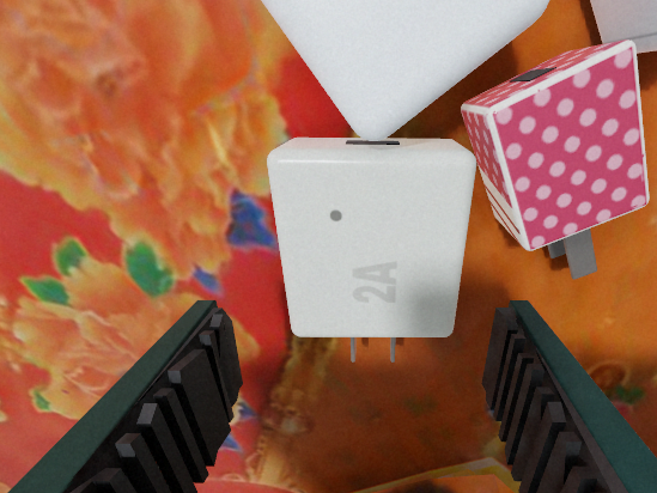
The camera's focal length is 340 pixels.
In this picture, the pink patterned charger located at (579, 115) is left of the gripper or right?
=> right
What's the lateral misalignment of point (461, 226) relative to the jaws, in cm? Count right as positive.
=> 2.2
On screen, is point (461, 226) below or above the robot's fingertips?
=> above
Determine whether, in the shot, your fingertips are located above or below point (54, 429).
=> above
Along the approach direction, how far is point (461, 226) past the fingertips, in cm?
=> 1.0
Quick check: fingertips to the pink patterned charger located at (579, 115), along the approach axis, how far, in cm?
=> 0.9
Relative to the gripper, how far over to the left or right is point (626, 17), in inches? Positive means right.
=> 2.1
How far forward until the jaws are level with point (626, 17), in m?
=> 0.021
